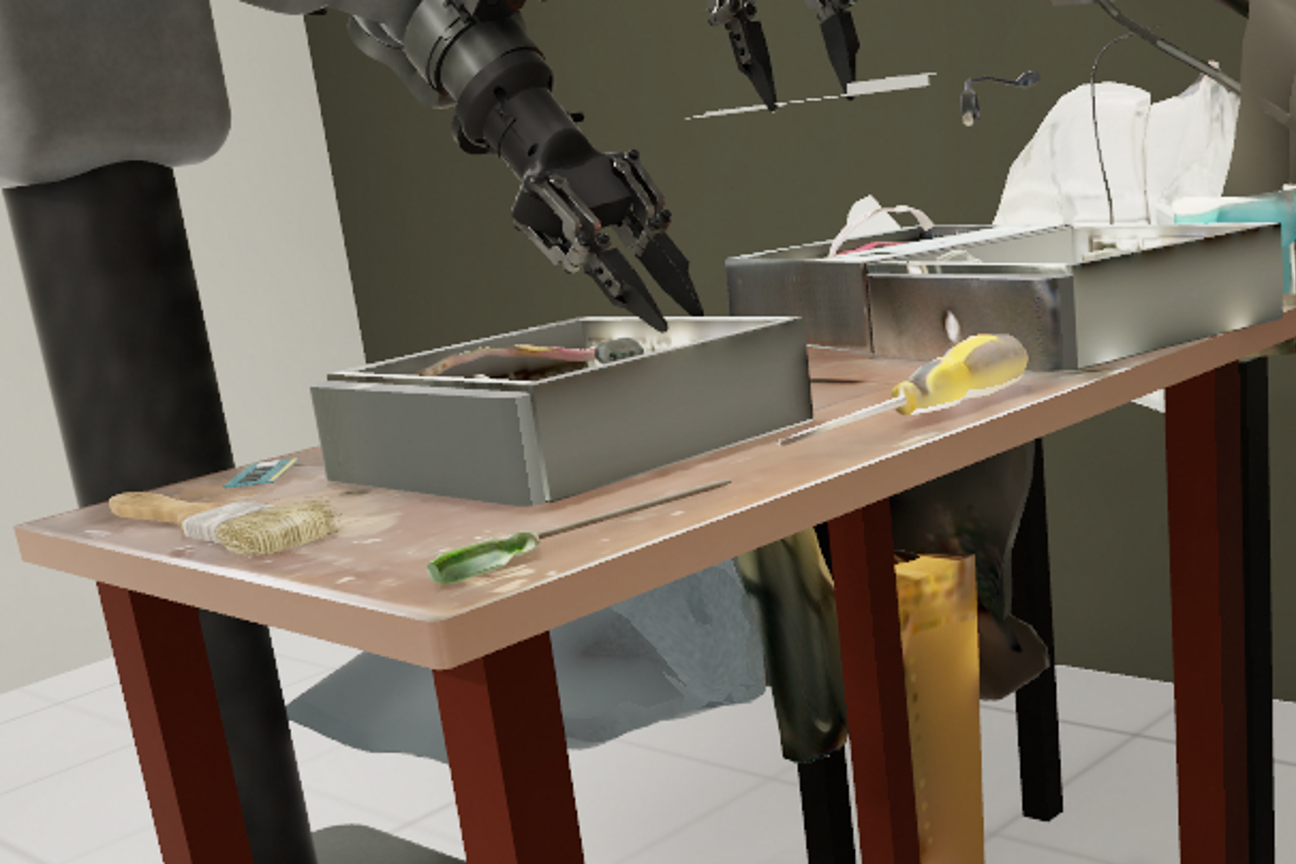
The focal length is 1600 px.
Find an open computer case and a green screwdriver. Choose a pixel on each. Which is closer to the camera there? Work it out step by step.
Open computer case: at (1083, 289), depth ≈ 97.0 cm
Green screwdriver: at (448, 567), depth ≈ 66.9 cm
Comparison: 66.9 < 97.0
Answer: green screwdriver
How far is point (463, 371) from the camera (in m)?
0.987
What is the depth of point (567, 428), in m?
0.801
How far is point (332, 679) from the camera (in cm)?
154.7
